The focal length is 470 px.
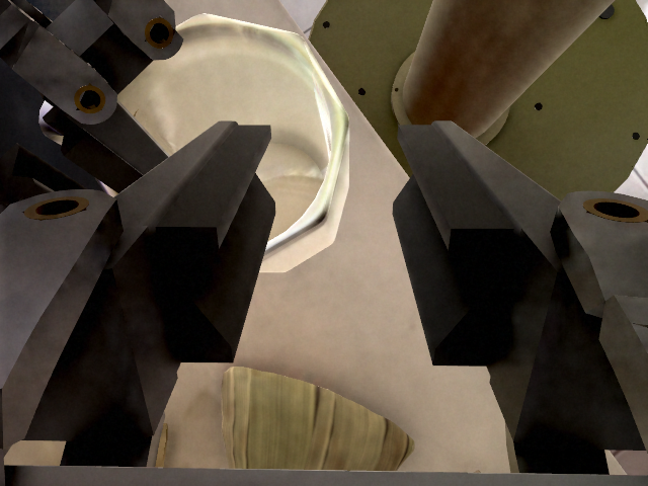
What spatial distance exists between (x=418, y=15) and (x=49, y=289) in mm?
854

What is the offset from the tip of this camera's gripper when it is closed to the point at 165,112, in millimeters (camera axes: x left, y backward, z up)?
(58, -56, 29)

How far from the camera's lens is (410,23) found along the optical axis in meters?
0.78

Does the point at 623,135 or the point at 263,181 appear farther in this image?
the point at 623,135

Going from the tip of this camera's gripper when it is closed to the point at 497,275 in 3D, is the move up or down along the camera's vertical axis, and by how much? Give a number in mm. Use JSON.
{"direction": "down", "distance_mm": 21}

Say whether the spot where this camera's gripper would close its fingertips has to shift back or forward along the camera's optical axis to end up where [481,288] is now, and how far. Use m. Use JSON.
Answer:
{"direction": "back", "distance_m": 0.048}

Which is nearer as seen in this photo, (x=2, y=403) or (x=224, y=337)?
(x=2, y=403)

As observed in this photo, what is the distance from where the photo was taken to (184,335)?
0.212 ft

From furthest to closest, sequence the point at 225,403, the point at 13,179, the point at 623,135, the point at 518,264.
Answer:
the point at 623,135 → the point at 225,403 → the point at 13,179 → the point at 518,264

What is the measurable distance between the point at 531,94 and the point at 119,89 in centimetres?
78.9

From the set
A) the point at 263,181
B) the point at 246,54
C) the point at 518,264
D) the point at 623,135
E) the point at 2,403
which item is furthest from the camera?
the point at 623,135

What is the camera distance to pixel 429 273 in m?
0.08

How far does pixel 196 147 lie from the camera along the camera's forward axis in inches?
3.34

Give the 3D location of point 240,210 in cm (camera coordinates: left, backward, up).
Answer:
(1.6, -9.1, 0.6)

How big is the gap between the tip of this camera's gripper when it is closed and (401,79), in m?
0.70

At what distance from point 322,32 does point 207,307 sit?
800mm

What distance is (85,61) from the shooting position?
0.309 feet

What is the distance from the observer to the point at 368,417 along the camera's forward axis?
0.25 metres

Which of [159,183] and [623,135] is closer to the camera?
[159,183]

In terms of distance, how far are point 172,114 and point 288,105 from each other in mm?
45

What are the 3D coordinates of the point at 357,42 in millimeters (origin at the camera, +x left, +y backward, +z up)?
(-57, -775, 335)

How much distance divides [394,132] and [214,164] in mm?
715

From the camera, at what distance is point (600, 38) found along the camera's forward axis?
76.5 centimetres

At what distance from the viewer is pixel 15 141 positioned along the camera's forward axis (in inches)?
11.66

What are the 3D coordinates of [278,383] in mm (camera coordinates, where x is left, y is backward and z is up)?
(25, -256, -77)

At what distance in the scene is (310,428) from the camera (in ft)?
0.79

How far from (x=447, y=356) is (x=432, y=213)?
2.0 centimetres
